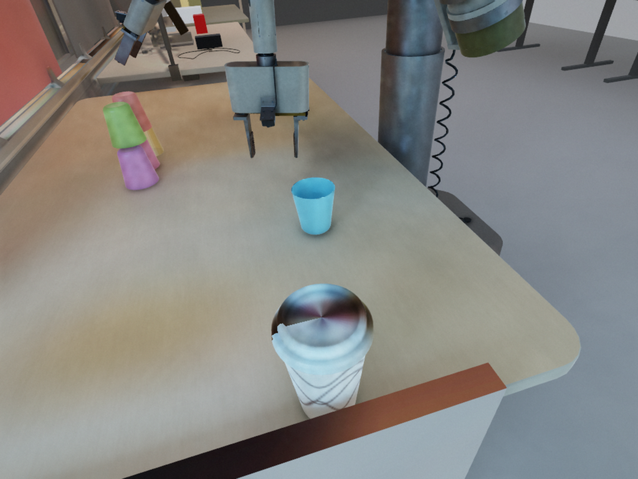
I'd like the distance from the camera to the blue plastic cup @ (312, 218). 24.6 in.
What depth would a depth sensor at the camera report for point (16, 388)? 17.6 in.
Can you estimate how far the blue plastic cup @ (312, 218) is from the green plastic cup @ (118, 112)? 19.6 in.
Does the green plastic cup @ (118, 112) fall at a range of less than 60 in from the camera? Return a boolean. True
From the viewpoint of this shot, is point (111, 317) under 10 in away? Return a boolean. False
If I'm looking through this camera, how far away is the purple plastic cup @ (147, 176)? 32.7 in.
